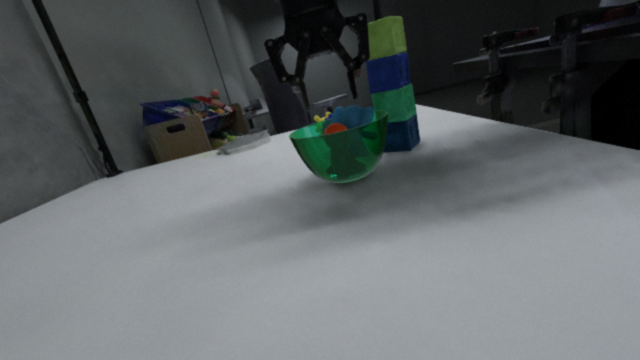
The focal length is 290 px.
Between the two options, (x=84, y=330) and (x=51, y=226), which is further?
(x=51, y=226)

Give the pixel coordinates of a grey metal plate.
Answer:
(235, 148)

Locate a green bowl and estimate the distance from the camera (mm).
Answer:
(334, 150), 379 mm

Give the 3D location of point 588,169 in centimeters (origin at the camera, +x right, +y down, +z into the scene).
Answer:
(27.8, -1.1, 30.0)

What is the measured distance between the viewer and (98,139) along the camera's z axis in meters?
1.062

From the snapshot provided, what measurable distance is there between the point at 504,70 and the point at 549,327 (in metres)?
0.598

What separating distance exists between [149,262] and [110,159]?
0.968m

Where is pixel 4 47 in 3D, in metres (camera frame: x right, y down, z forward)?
(-0.969, -0.407, 0.890)

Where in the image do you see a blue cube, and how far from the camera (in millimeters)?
[389, 66], 470 millimeters

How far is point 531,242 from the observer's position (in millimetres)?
219

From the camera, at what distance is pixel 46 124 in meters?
0.967

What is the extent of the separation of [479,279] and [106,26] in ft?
6.790

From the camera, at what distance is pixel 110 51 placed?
61.09 inches

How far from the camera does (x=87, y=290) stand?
31.4 centimetres

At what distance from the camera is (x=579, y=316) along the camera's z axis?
0.513 feet

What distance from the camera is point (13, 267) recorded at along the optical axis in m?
0.435

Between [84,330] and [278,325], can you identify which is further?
[84,330]

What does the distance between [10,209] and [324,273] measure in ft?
3.376

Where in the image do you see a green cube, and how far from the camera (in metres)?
(404, 106), 0.480 metres

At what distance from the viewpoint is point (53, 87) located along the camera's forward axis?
1.025 m

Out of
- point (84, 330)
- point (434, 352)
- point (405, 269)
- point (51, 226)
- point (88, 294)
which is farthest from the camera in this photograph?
point (51, 226)
